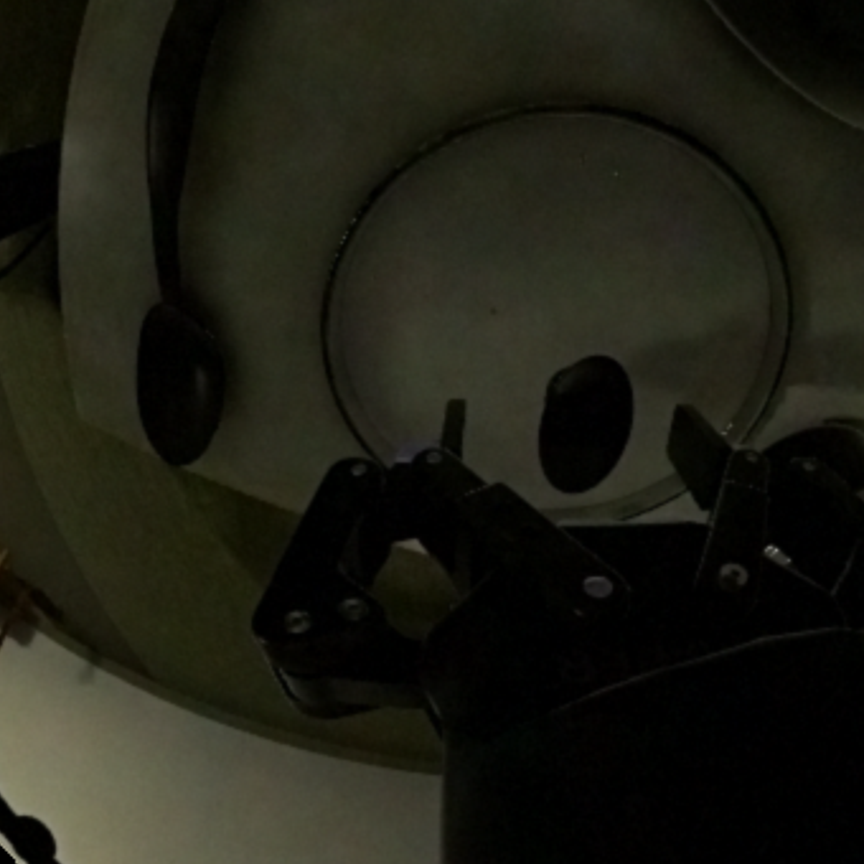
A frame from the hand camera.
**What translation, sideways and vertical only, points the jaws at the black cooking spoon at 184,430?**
Go 8.2 inches to the left and 1.4 inches down.

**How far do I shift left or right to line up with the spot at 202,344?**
Maybe 7.3 inches to the left.

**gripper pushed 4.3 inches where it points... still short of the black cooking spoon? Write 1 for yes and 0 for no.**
0

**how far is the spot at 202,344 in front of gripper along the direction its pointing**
It's 2.2 inches.

